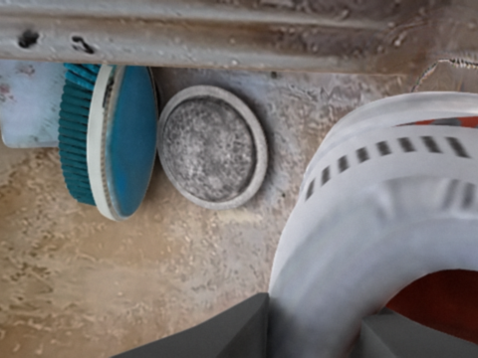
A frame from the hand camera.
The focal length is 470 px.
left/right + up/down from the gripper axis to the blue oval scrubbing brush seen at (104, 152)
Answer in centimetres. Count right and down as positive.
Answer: [-14.0, 1.7]
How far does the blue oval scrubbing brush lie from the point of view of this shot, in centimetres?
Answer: 32.9
